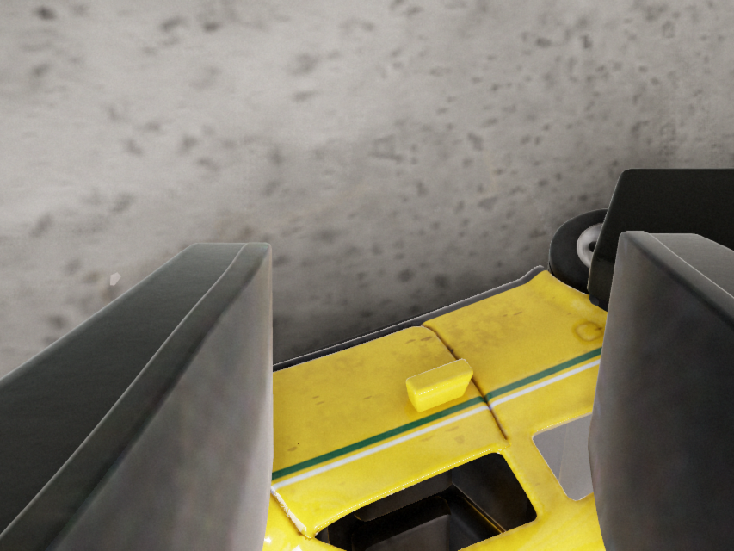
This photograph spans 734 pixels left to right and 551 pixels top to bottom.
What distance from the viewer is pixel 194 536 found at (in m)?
0.05

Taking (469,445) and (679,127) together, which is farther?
(679,127)

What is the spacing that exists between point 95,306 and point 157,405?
7.6 centimetres

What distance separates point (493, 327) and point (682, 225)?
0.02 metres

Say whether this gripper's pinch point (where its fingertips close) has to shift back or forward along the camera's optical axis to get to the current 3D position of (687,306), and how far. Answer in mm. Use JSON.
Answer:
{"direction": "back", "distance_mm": 21}

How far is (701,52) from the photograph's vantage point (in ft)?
0.47

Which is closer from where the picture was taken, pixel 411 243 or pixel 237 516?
pixel 237 516

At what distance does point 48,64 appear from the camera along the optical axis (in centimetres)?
10.3

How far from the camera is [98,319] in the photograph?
5.2 cm

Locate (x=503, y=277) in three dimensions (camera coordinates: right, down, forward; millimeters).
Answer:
(20, 0, 139)

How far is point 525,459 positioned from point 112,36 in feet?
0.21

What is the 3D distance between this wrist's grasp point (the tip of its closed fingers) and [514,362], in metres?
0.03

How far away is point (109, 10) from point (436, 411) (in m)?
0.06

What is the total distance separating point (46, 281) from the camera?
0.361 ft

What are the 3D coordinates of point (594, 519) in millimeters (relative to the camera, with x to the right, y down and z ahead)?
(22, 24, 92)

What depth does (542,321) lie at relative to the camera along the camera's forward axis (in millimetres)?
106

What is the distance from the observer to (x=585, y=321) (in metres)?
0.11

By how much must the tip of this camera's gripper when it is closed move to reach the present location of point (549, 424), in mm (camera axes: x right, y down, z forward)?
(13, 11, 22)

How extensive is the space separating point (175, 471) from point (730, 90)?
0.420ft

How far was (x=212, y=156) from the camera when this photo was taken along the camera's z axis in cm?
11.4

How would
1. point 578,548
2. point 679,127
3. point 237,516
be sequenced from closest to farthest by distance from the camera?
point 237,516, point 578,548, point 679,127

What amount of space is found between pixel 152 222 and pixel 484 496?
50mm

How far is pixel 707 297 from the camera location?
0.175 ft

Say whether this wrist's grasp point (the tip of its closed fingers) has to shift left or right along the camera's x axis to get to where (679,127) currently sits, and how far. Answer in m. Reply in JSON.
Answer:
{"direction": "right", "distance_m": 0.042}

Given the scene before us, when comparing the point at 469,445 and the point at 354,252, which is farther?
the point at 354,252

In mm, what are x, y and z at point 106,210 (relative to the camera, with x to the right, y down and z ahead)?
(-30, -8, 111)

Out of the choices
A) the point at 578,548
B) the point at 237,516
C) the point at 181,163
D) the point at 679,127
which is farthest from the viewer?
the point at 679,127
